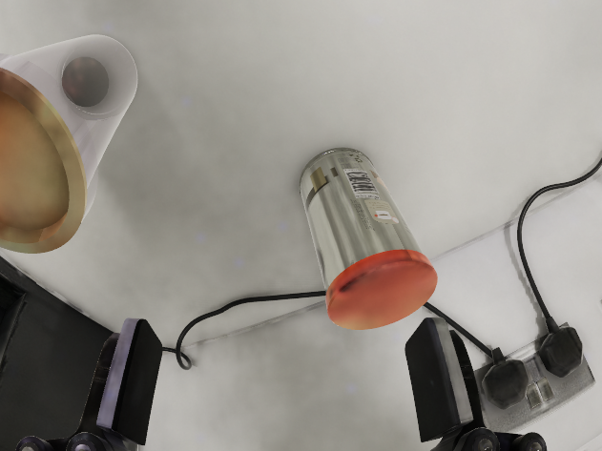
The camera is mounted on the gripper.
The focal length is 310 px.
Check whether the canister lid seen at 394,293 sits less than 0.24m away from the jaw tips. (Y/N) Y
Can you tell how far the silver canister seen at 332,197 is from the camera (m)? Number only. 0.222
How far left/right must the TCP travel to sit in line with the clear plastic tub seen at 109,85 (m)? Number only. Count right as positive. -0.093
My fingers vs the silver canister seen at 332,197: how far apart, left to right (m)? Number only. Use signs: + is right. +0.039
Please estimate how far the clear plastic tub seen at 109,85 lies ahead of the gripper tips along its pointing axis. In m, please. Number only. 0.098
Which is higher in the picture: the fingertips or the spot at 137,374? the fingertips
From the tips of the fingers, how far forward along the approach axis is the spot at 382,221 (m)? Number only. 0.085
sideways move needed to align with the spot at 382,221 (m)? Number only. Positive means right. +0.066
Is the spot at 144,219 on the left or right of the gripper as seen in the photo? left
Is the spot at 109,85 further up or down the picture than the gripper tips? up
